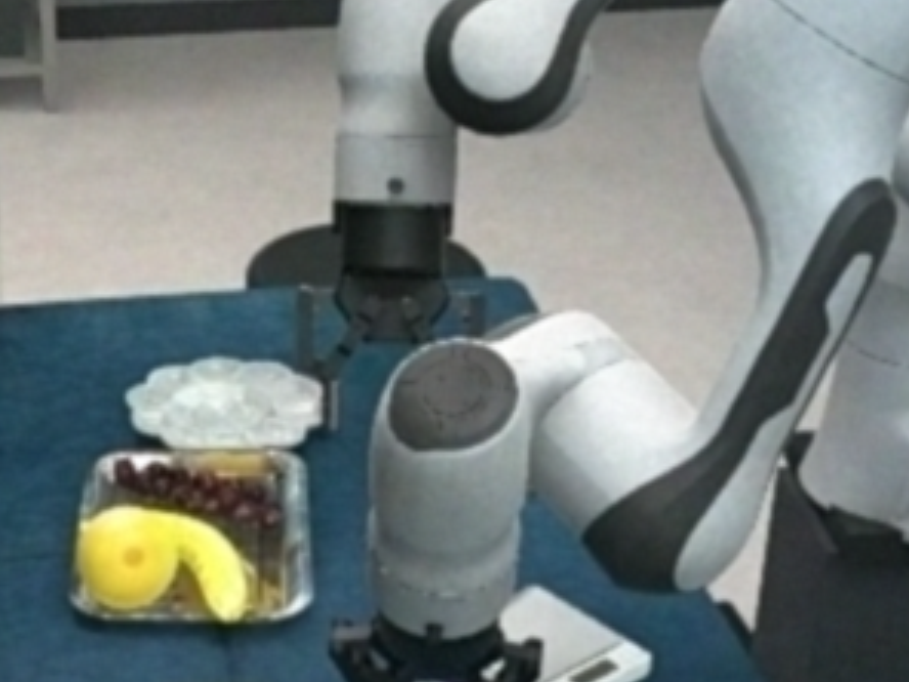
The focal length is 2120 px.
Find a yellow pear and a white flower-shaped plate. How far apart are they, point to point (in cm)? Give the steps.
Yellow pear: pixel (136, 557), depth ≈ 159.6 cm
White flower-shaped plate: pixel (188, 419), depth ≈ 189.6 cm
Offset in the image plane ≈ 10.6 cm
Depth offset = 189.6 - 159.6 = 30.0 cm
Distance = √(offset in the image plane² + depth offset²) = √(10.6² + 30.0²) = 31.8 cm
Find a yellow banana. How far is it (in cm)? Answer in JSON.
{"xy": [228, 603], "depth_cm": 158.2}
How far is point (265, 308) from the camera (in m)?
2.11
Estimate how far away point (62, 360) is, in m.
2.00
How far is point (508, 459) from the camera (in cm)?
112.2
